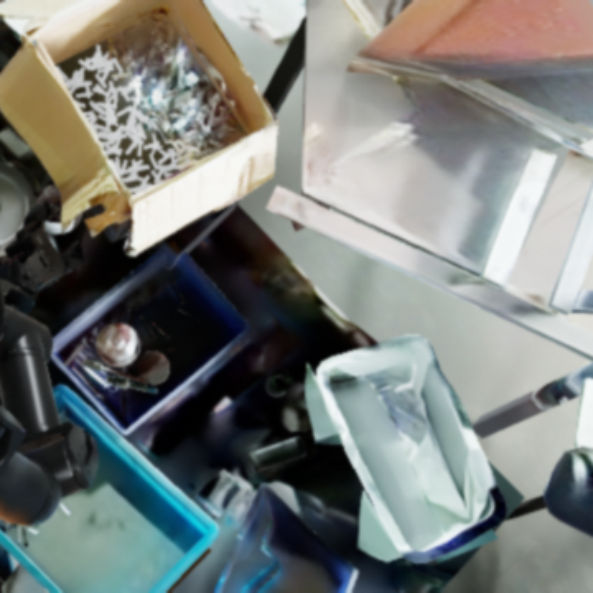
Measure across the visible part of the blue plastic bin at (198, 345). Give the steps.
Actual span ~ 28.3 cm
Edge pixels: (84, 393), (212, 283)
Span in the image = sqrt((212 - 84)**2 + (393 - 283)**2) = 169 px
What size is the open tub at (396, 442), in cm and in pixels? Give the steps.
Actual span ~ 37.2 cm
Edge pixels: (361, 347), (443, 556)
Span in the image = sqrt((443 - 361)**2 + (556 - 347)**2) = 225 px
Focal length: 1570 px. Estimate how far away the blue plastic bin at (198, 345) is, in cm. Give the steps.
Depth = focal length * actual span / span in the image = 1570 * 28.3 / 169 = 262.9 cm
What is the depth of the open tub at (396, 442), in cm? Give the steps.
Depth = focal length * actual span / span in the image = 1570 * 37.2 / 225 = 259.6 cm
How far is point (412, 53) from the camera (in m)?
2.532
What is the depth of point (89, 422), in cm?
254.0
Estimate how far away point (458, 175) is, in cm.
257.1
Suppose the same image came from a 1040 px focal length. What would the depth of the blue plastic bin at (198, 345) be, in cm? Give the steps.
Depth = focal length * actual span / span in the image = 1040 * 28.3 / 169 = 174.2 cm
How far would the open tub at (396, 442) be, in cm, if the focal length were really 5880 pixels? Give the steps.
Depth = focal length * actual span / span in the image = 5880 * 37.2 / 225 = 972.2 cm
